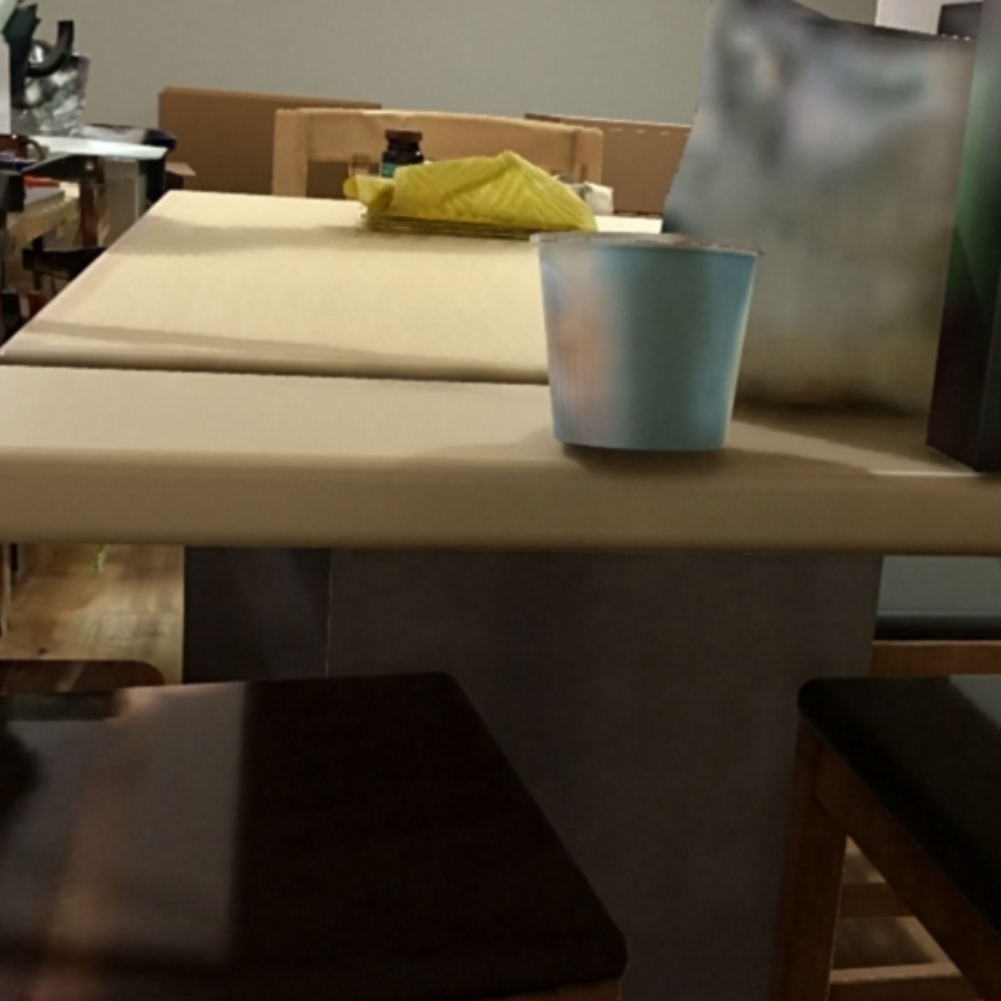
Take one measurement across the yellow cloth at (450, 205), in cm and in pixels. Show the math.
Real size ≈ 21.4 cm
Opposite edges: (355, 219), (571, 188)
Size in pixels = √((571 − 355)² + (219 − 188)²) = 218 px
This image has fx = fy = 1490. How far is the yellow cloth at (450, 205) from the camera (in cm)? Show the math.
Depth = focal length × real size ÷ size in pixels = 1490 × 21.4 ÷ 218 = 146.3 cm
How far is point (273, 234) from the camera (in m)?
1.33
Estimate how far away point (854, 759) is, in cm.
107.2
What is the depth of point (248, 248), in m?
1.20
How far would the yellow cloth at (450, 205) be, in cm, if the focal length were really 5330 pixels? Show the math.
Depth = focal length × real size ÷ size in pixels = 5330 × 21.4 ÷ 218 = 523.2 cm
